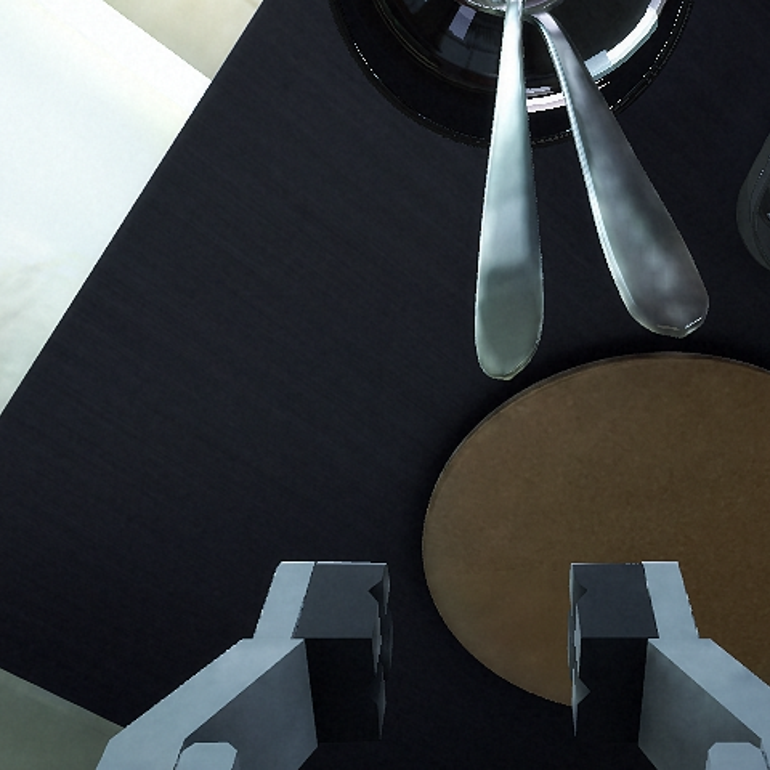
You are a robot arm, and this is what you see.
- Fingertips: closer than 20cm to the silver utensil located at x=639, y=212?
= yes
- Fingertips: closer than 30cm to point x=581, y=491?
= yes
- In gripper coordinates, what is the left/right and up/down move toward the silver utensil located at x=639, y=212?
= right: 2.7cm, up: 4.0cm
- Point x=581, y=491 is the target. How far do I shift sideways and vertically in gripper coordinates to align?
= right: 3.4cm, down: 11.2cm
